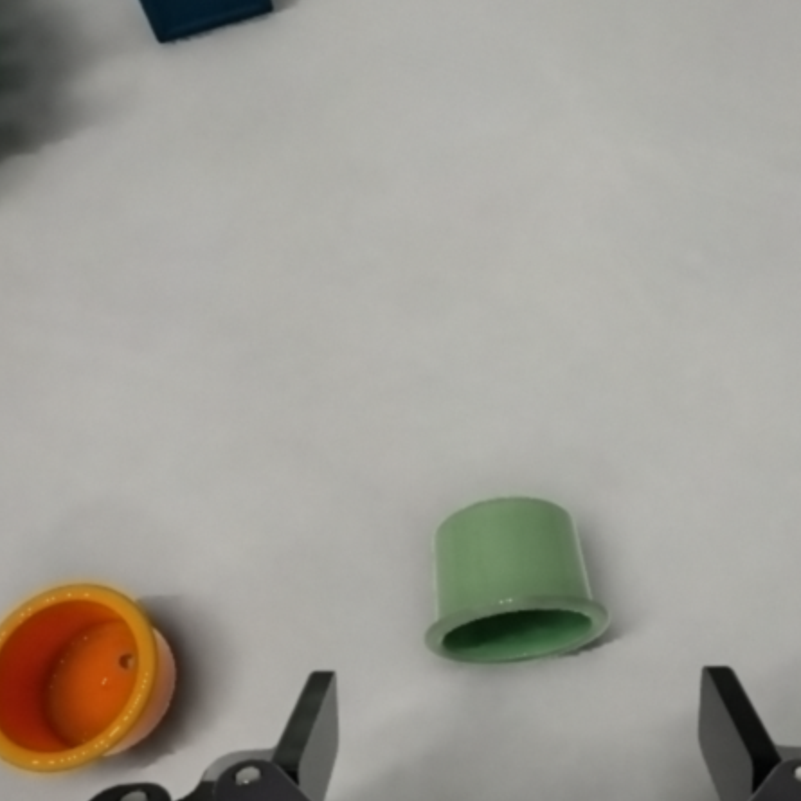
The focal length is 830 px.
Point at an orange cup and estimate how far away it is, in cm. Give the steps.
Location: (40, 695)
Endpoints: (28, 599), (107, 755)
Apparent size = sqrt((107 - 28)^2 + (755 - 599)^2) = 175 px
Real size: about 5.1 cm
Distance from the camera = focal length * real size / apparent size = 830 * 5.1 / 175 = 24.2 cm
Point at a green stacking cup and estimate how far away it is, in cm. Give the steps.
Location: (533, 582)
Endpoints: (433, 580), (586, 580)
Apparent size = 586 - 433 = 153 px
Real size: about 4.5 cm
Distance from the camera = focal length * real size / apparent size = 830 * 4.5 / 153 = 24.4 cm
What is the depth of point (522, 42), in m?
0.379
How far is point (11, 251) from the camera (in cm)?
33.0
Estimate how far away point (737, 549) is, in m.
0.283
